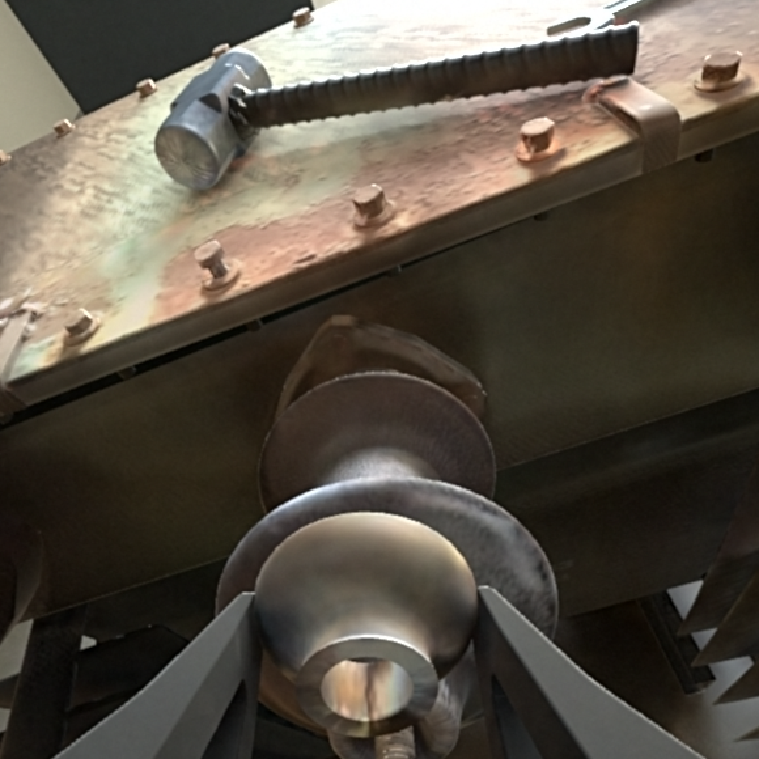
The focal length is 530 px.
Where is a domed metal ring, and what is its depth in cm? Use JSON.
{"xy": [361, 573], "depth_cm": 8.7}
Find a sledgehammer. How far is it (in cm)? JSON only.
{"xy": [208, 141], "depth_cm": 34.5}
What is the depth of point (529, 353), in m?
0.37
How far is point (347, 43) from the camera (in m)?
0.47
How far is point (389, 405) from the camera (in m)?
0.27
